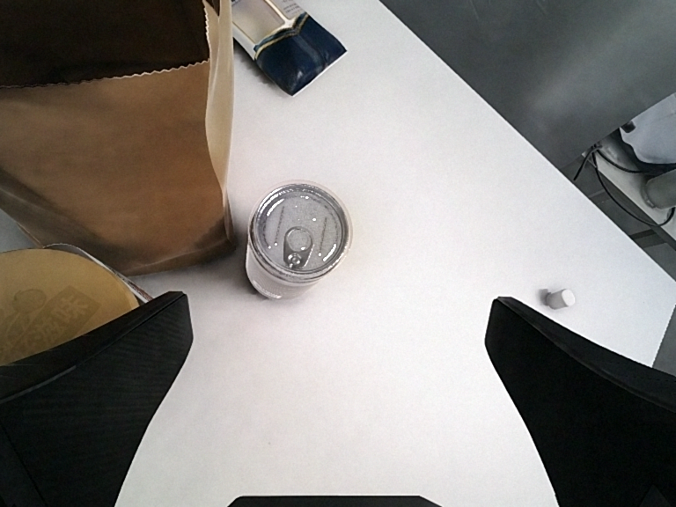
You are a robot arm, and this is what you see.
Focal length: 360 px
What's the distance from my viewpoint to the can at column 290, row 254? Answer in centimetres. No need to be exact.
=> Somewhere near 24 centimetres.
Estimate the camera's range to the small white cylinder at column 564, row 299. Answer in centimetres. No need to be exact.
=> Roughly 41 centimetres.
How far would I have to move to get from the small white cylinder at column 564, row 299 to the can at column 290, row 254 in a straight line? Answer in centimetres. No need to be exact.
=> Somewhere around 34 centimetres.
I need to know: is pixel column 450, row 163 nearer the camera than pixel column 136, row 224 is?
=> No.
